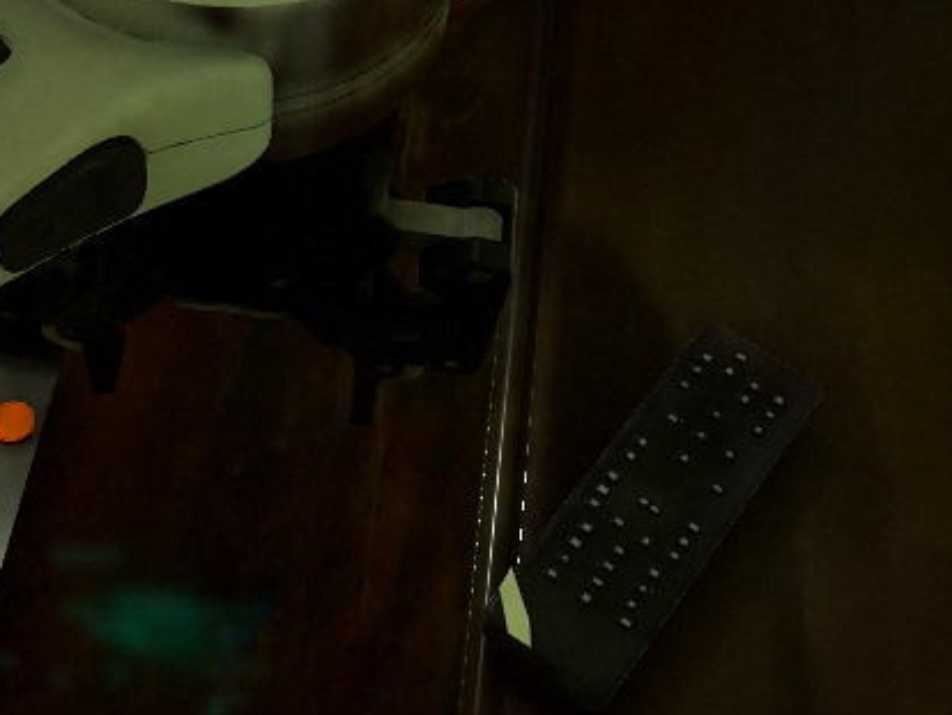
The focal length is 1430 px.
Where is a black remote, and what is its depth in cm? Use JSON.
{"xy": [727, 396], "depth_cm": 54.5}
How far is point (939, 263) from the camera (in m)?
0.615
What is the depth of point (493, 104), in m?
0.676
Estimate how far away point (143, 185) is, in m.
0.256
